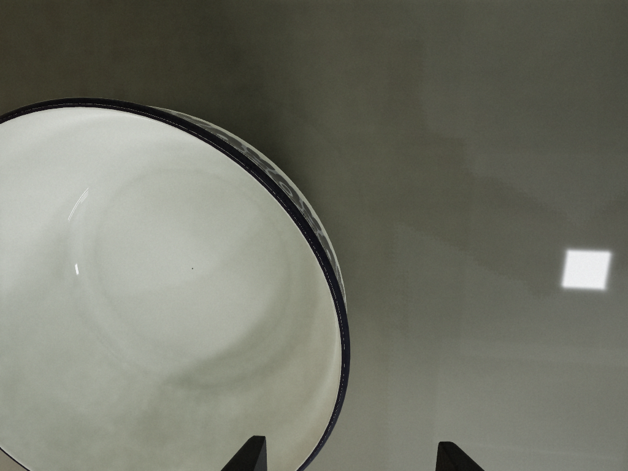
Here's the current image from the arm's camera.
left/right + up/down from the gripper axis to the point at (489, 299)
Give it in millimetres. Right: 63 millimetres, down: 14 millimetres.
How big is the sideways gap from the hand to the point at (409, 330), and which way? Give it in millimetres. Right: 31 millimetres.
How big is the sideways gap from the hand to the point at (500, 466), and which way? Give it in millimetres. Right: 78 millimetres.
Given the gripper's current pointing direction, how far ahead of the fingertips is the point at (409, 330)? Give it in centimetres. 11.1 centimetres.
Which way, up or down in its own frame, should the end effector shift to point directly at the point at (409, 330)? Down.
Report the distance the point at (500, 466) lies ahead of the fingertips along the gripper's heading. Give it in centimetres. 10.5 centimetres.
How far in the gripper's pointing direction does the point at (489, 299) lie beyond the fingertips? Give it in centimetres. 10.7 centimetres.
